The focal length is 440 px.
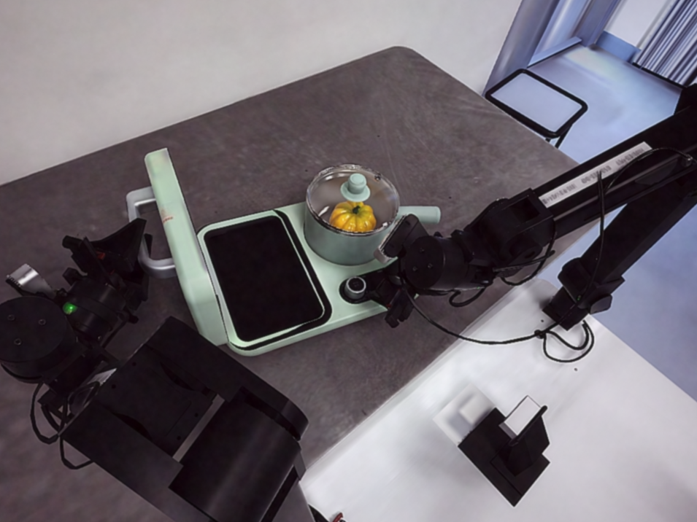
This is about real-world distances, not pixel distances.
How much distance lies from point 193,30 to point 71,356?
74.5cm

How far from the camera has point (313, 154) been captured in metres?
1.013

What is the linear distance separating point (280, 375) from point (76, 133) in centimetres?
64.3

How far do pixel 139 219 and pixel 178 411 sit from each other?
34.1 centimetres

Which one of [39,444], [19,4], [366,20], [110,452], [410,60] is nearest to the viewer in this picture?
[110,452]

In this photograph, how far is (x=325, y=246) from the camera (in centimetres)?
74.7

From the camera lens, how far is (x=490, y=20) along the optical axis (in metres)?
1.623

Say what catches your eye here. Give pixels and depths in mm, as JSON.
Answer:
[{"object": "clear lid", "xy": [355, 202], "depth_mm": 720}]

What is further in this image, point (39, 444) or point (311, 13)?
point (311, 13)

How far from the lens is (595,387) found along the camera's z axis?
0.751 meters

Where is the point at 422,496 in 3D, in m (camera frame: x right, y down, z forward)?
(0.103, 0.330, 0.619)

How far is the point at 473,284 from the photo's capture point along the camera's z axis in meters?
0.529

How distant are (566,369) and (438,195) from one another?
17.22 inches

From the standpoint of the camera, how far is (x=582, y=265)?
0.704 metres

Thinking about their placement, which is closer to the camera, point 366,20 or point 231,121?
point 231,121

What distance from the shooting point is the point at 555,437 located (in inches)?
27.22

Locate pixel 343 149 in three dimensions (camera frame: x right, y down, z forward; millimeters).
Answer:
(-13, -261, 1037)

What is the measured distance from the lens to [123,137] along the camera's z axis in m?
0.954
